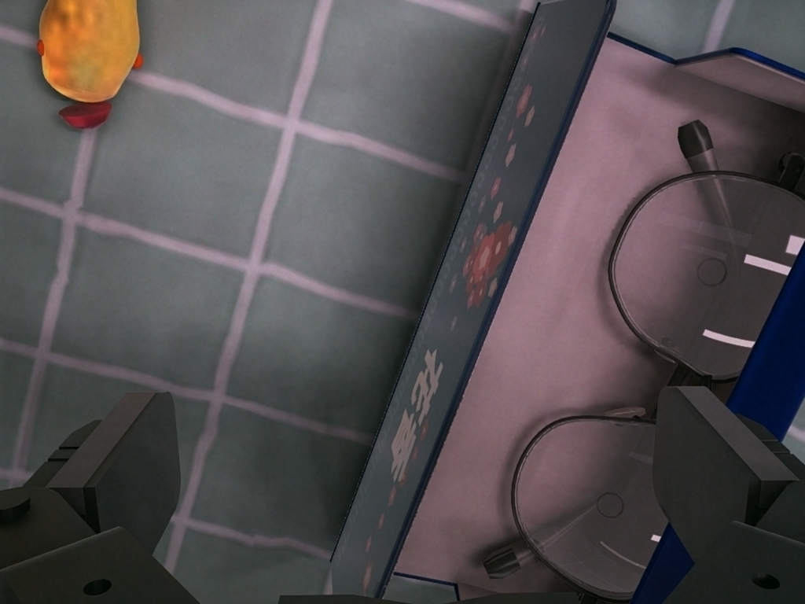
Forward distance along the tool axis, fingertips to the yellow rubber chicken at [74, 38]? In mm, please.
~55 millimetres

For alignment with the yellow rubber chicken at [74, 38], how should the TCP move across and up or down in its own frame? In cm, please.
7.7 centimetres to the left, 7.1 centimetres up

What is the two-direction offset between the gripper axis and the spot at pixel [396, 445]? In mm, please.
4 millimetres to the left, 25 millimetres down

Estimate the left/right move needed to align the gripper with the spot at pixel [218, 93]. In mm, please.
48 millimetres to the left

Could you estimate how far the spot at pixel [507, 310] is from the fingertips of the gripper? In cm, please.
~7.4 centimetres

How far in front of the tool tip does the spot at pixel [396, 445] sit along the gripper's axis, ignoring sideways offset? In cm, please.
~4.3 centimetres

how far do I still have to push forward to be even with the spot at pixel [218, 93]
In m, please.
~0.071 metres

